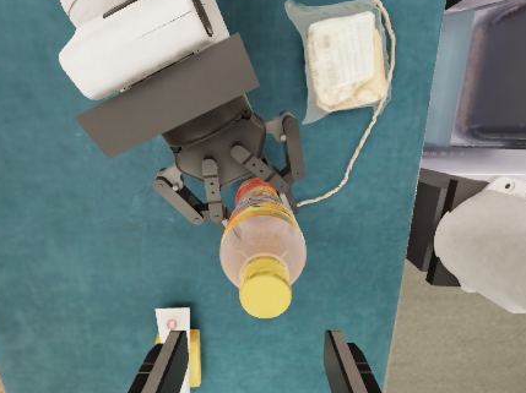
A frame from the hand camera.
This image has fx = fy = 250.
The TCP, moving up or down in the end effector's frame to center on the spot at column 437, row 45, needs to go 8.2 inches up.
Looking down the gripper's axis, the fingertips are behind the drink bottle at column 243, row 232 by 2.4 inches.
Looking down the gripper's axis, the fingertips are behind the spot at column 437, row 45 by 10.5 inches.
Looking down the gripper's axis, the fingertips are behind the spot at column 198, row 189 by 10.5 inches.
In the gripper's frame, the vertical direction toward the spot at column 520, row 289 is down.
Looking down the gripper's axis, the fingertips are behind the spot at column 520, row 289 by 5.6 inches.
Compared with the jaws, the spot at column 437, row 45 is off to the right.
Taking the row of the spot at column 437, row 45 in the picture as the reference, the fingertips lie below it.
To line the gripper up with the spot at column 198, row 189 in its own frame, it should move 3.5 inches left and 0.7 inches up.
